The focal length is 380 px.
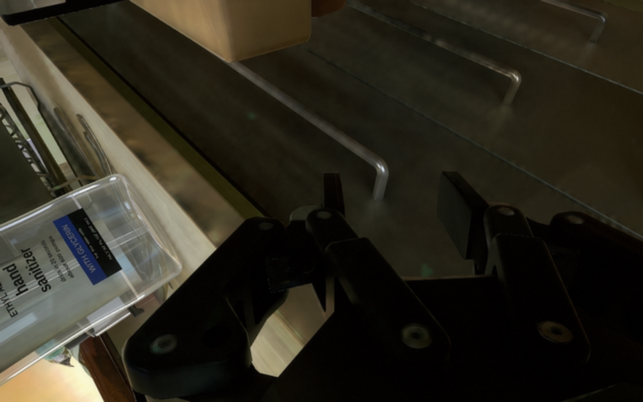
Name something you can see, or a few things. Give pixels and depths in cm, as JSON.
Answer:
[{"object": "clear pump bottle", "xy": [76, 257], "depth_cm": 26.7}, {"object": "plate rack", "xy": [26, 186], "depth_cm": 46.6}, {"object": "silver spoon", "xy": [108, 170], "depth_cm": 35.0}]

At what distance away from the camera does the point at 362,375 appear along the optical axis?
0.069m

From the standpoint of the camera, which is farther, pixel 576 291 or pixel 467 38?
pixel 467 38

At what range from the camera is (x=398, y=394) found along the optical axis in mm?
65

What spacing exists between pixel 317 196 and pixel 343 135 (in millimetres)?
48

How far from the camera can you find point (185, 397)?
7.3 centimetres

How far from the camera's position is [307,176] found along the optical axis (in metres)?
0.296

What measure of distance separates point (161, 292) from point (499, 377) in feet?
1.248

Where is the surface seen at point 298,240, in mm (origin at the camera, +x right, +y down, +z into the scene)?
(-7, 12, 117)

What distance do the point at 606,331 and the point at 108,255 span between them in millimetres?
289

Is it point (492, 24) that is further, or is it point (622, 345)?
point (492, 24)

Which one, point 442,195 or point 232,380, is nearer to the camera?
point 232,380

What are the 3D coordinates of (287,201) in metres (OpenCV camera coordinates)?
(-0.025, 0.000, 0.278)

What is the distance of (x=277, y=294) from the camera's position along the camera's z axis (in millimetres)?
120

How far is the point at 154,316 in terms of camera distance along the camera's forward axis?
8.0 cm

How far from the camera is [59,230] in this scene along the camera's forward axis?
0.270 m

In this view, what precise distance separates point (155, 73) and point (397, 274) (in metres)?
0.383

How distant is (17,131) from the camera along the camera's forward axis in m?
0.603
